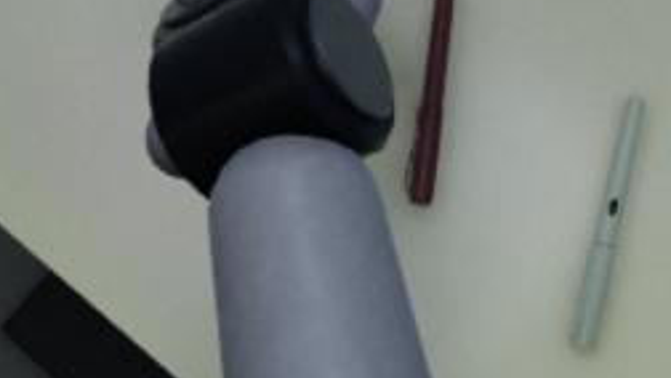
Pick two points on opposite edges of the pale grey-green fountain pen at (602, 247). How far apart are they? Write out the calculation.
Real size ≈ 14.1 cm
Opposite edges: (580, 348), (637, 95)
Apparent size = √((637 − 580)² + (348 − 95)²) = 259 px
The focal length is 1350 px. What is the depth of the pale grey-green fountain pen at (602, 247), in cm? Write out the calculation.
Distance = focal length × real size / apparent size = 1350 × 14.1 / 259 = 73.5 cm
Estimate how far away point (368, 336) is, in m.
0.363
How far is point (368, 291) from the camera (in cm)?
37.2
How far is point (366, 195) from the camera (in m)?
0.395
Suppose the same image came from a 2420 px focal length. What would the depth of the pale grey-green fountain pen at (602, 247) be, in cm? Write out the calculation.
Distance = focal length × real size / apparent size = 2420 × 14.1 / 259 = 131.7 cm
